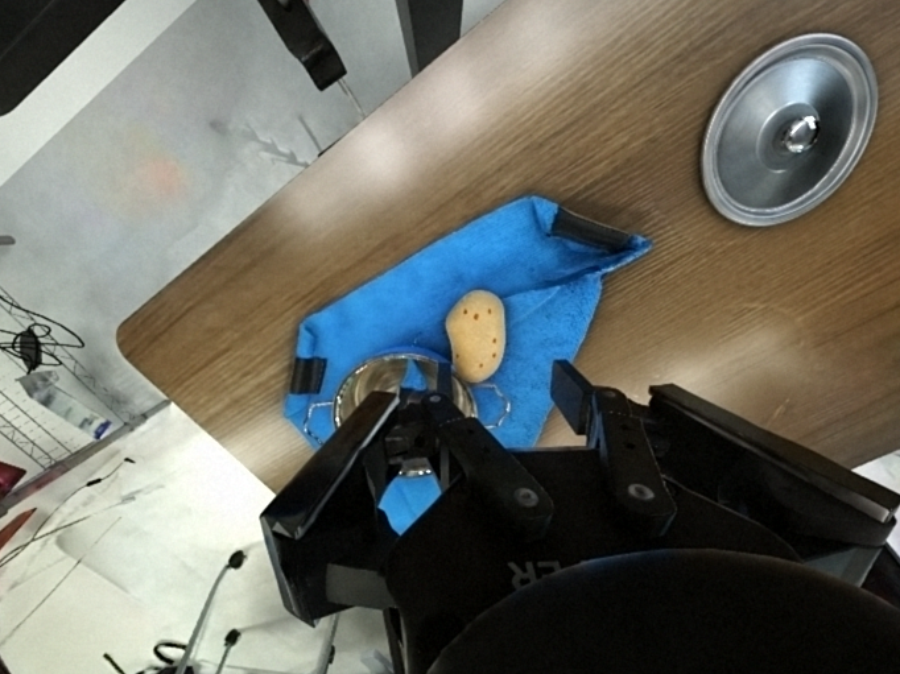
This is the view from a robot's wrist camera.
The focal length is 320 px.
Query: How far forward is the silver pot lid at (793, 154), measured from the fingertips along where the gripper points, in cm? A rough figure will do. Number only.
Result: 7
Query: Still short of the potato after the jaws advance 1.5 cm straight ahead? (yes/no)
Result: Yes.
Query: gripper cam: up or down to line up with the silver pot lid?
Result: up
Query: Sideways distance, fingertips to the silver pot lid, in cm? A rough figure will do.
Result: 18 right
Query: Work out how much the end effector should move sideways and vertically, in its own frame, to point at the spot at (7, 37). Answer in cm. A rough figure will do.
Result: 20 left, 14 up
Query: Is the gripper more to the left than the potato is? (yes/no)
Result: No.
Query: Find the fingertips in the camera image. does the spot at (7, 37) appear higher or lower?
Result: Higher.
